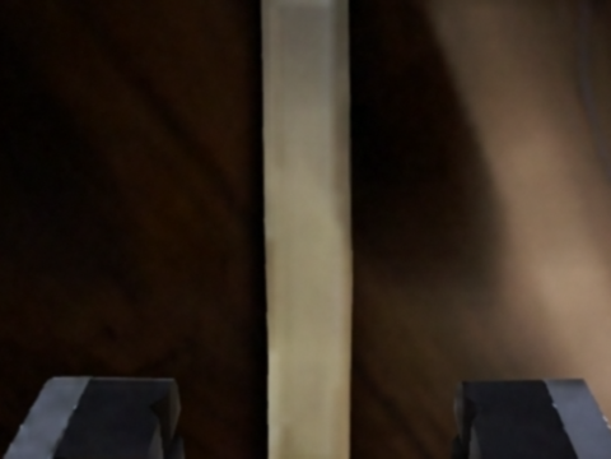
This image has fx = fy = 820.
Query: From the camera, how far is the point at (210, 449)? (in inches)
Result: 5.2
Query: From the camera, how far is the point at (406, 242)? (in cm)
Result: 11.1
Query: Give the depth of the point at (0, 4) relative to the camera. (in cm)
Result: 9.6
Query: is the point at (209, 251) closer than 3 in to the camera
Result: no
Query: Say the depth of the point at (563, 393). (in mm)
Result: 92
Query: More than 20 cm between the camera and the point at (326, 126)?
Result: no
